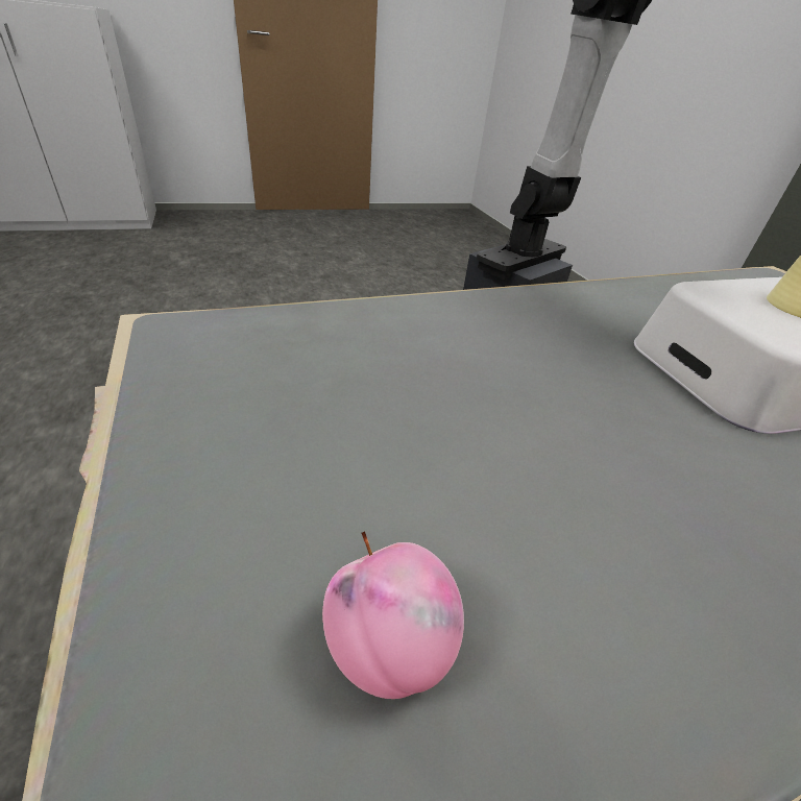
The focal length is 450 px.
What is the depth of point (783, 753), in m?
0.252
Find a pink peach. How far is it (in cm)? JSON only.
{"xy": [371, 613], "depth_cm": 22.1}
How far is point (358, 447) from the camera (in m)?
0.414
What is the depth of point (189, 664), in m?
0.261
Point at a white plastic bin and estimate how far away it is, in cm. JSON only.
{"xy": [738, 328], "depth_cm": 48.1}
